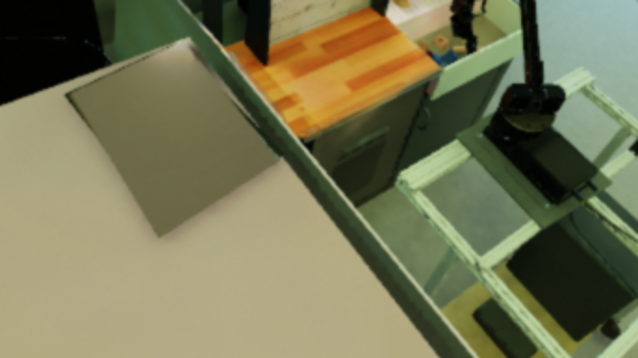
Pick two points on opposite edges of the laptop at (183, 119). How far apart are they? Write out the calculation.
Physical size ≈ 20.9 cm
Opposite edges: (115, 165), (224, 92)
Size in the image = sqrt((224 - 115)^2 + (165 - 92)^2) = 131 px
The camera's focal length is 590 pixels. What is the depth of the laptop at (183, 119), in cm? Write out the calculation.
Depth = focal length * physical size / size in the image = 590 * 20.9 / 131 = 94.1 cm
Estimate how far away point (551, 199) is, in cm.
102.6
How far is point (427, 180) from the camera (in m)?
1.053
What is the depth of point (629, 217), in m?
1.257
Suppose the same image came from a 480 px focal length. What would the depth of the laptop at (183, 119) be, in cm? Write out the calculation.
Depth = focal length * physical size / size in the image = 480 * 20.9 / 131 = 76.6 cm
